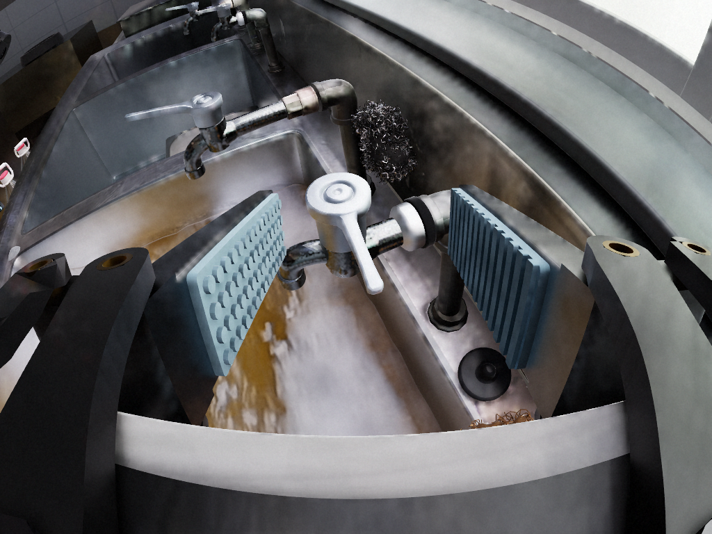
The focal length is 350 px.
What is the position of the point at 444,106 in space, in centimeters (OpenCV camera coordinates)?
(6.7, -12.1, 23.8)

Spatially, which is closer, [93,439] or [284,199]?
[93,439]

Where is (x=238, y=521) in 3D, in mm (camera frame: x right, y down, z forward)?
(-7, 15, 16)

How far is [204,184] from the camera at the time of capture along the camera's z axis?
476 millimetres

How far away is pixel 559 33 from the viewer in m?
0.276

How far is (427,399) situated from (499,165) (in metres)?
0.255

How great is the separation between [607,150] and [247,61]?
875mm

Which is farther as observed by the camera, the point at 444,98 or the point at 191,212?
the point at 191,212

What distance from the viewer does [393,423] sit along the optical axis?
1.140ft

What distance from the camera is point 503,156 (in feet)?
0.665

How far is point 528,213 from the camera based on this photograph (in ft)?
0.659

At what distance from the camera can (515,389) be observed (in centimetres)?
26.0

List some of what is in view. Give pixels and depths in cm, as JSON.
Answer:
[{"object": "brown scourer", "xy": [498, 423], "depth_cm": 22.3}, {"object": "white tap lever", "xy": [338, 223], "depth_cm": 14.1}, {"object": "black sink stopper", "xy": [485, 377], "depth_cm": 25.3}, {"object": "long tap lever", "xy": [206, 110], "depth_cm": 22.2}]

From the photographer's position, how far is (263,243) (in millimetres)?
86

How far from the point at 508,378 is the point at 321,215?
21.4cm

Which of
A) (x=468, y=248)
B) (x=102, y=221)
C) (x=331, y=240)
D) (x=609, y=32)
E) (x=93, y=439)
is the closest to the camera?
(x=93, y=439)

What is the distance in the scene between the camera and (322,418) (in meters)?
0.354
